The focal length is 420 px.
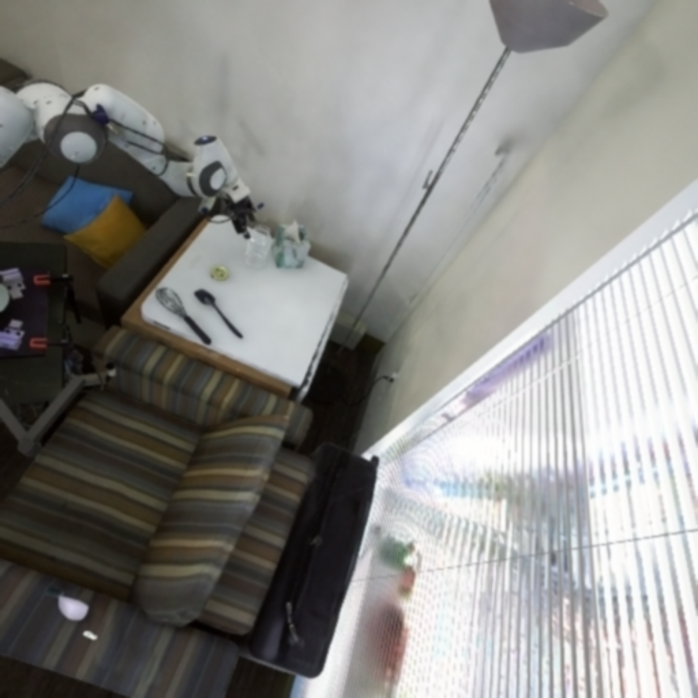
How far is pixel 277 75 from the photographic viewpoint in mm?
1477

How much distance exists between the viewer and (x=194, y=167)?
121.1 cm

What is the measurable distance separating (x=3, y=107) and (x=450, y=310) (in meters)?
1.34

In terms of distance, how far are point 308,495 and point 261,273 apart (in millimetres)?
866

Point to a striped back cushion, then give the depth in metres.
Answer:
(246,457), 1.222 metres

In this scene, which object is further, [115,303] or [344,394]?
[344,394]

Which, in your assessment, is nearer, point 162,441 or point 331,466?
point 162,441

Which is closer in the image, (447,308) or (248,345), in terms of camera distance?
(248,345)

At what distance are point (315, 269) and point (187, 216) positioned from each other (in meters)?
0.58

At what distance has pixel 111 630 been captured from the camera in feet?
3.30

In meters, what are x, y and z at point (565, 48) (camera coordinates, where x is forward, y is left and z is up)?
(1.206, -0.626, 0.871)

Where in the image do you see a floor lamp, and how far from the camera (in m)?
(559, 23), 0.824 m

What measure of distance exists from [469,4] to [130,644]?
1.92 m

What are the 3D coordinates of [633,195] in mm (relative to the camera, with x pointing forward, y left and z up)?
(816, -557, 301)

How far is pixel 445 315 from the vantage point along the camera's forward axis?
1601mm

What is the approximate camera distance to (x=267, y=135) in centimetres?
165.7

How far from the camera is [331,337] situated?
242.0 cm

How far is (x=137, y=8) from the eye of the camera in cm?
143.7

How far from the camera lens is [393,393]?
179.8 cm
